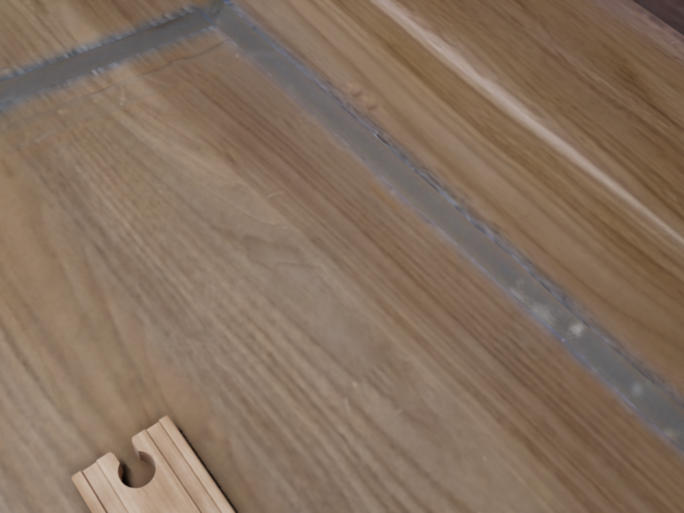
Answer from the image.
Q1. What's the depth of the point at (234, 93) in this frame?
A1. 14.3 in

Q2. Under 20 in from the camera, the point at (612, 389)? Write 1 for yes and 0 for no.
A2. 1

Q3. depth from camera for the point at (604, 161)
A3. 15.1 in

Q4. Any idea how far the point at (391, 155) is from the point at (445, 242)?
A4. 2.4 in

Q5. What's the camera's distance to the point at (436, 273)?
A5. 12.5 in

